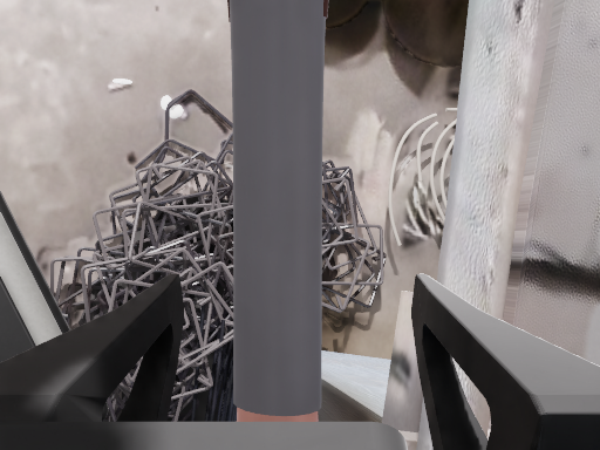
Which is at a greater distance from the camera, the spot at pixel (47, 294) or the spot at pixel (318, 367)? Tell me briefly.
Farther: the spot at pixel (47, 294)

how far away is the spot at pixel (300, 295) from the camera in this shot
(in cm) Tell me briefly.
Roughly 15.8 centimetres.

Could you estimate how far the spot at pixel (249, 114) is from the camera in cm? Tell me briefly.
Roughly 15.5 centimetres.

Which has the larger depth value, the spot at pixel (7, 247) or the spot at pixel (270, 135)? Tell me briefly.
Farther: the spot at pixel (7, 247)

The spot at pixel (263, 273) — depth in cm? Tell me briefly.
Somewhere near 15.8 centimetres.

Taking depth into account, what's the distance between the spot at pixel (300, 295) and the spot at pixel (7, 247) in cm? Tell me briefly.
Around 97.2 centimetres.

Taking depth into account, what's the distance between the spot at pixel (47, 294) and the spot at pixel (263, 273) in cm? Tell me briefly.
Around 104.0 centimetres.

